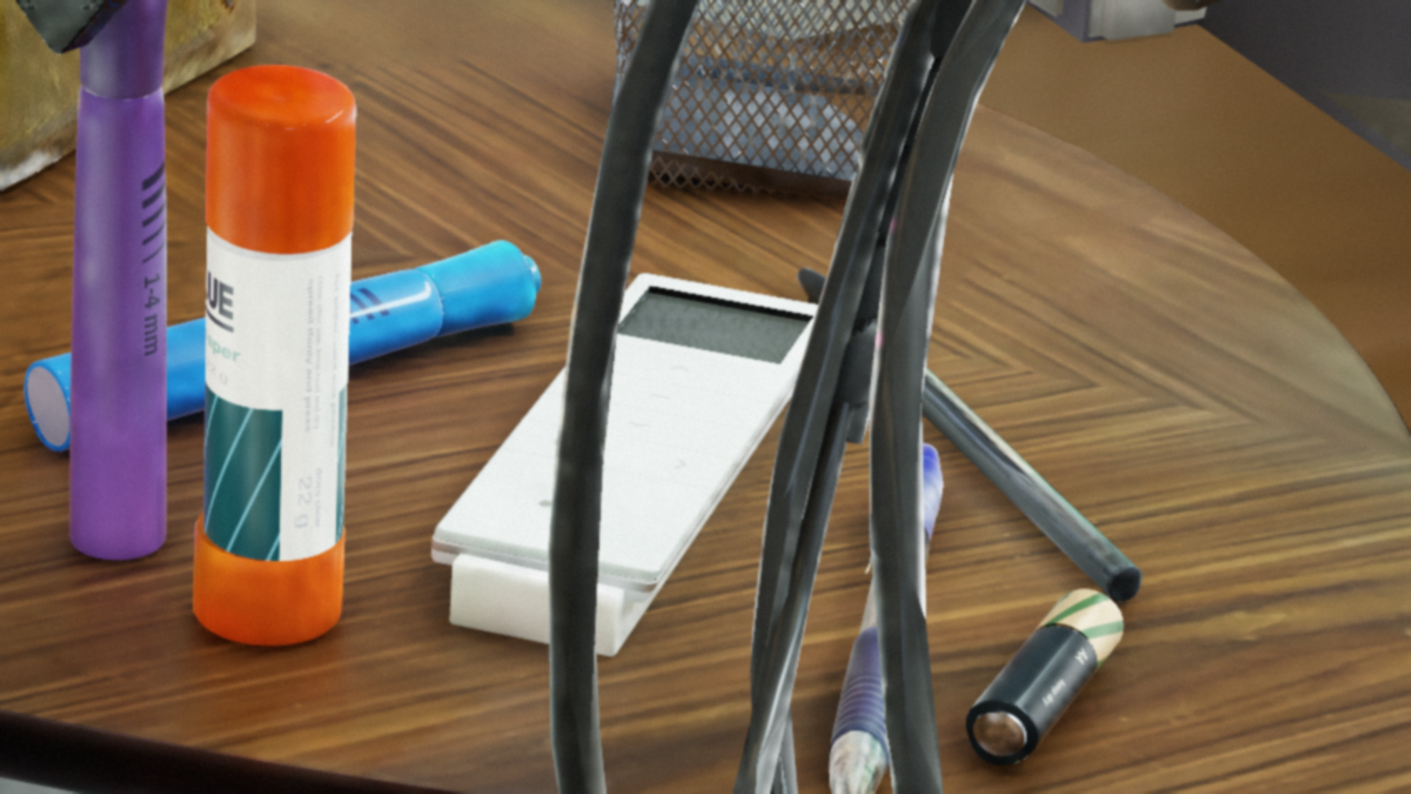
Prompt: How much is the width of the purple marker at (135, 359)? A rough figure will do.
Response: The purple marker at (135, 359) is approximately 0.02 m in width.

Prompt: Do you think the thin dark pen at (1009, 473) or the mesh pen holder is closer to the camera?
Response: Between the thin dark pen at (1009, 473) and the mesh pen holder, the one more in the foreground is the thin dark pen.

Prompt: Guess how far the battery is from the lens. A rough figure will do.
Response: The camera's distance to the battery comes out to 0.79 m.

